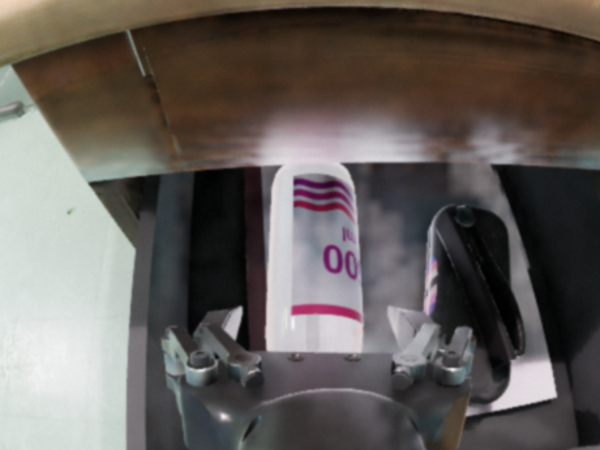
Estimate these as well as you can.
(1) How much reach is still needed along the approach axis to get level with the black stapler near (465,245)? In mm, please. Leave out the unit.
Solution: 24
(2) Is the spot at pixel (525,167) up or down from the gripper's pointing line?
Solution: up
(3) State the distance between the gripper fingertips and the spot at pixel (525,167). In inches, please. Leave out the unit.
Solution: 10.0
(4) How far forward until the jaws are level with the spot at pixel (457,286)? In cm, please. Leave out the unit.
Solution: 3.3
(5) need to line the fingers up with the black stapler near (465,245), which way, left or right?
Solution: right
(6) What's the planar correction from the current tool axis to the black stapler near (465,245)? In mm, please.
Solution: 99 to the right, then 35 up
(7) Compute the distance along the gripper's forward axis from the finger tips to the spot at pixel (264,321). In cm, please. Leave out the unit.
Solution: 5.4
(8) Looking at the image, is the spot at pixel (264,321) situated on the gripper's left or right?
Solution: left
